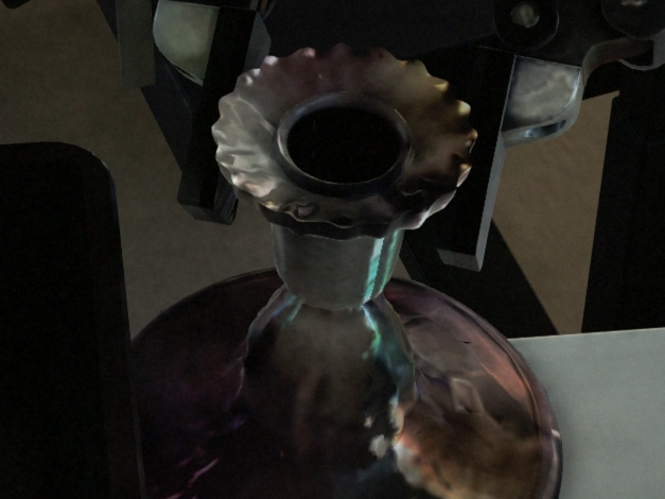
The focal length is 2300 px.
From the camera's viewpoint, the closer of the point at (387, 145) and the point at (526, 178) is the point at (387, 145).
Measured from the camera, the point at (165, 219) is 2.00 m away.
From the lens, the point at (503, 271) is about 1.80 m away.
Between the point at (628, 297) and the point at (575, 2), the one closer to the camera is the point at (575, 2).
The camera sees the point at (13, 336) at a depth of 0.46 m.
